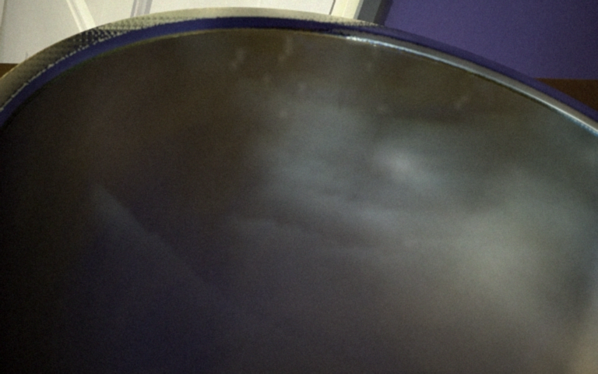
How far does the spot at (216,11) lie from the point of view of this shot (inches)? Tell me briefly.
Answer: About 11.3 inches.
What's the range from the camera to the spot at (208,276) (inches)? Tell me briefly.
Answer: 11.8 inches from the camera.
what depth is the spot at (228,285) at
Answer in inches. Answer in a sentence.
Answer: It's about 11.9 inches away.
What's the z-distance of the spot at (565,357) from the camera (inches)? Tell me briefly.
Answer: Estimated at 11.9 inches.
